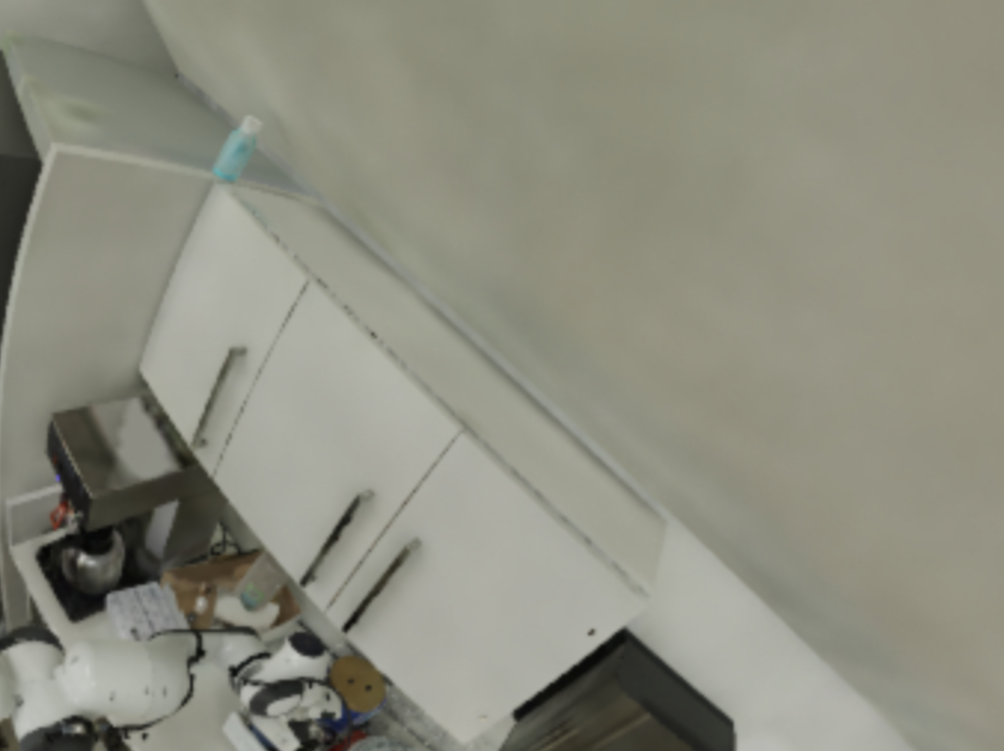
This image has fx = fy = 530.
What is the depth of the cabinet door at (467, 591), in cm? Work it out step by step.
Physical size ≈ 34.0 cm
Endpoints: (392, 521), (558, 676)
Size in pixels = √((558 - 392)² + (676 - 521)²) = 227 px
Distance from the camera = focal length × physical size / size in pixels = 530 × 34.0 / 227 = 79.4 cm
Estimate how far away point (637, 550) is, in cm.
77.9
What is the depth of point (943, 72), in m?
0.153
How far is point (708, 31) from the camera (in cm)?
23.0
